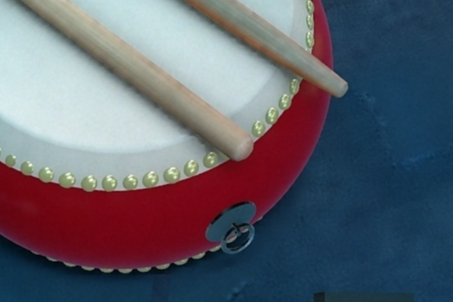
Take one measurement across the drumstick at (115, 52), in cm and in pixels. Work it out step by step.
Actual size ≈ 1.5 cm
Opposite edges: (106, 65), (124, 41)
Size in the image = √((124 − 106)² + (65 − 41)²) = 30 px
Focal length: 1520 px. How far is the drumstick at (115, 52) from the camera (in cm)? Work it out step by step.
Depth = focal length × actual size / size in the image = 1520 × 1.5 / 30 = 76.0 cm
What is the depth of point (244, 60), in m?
0.787
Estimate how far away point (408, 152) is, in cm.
89.9
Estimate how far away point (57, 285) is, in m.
0.864
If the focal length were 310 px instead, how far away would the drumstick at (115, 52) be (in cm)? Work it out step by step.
Depth = focal length × actual size / size in the image = 310 × 1.5 / 30 = 15.5 cm
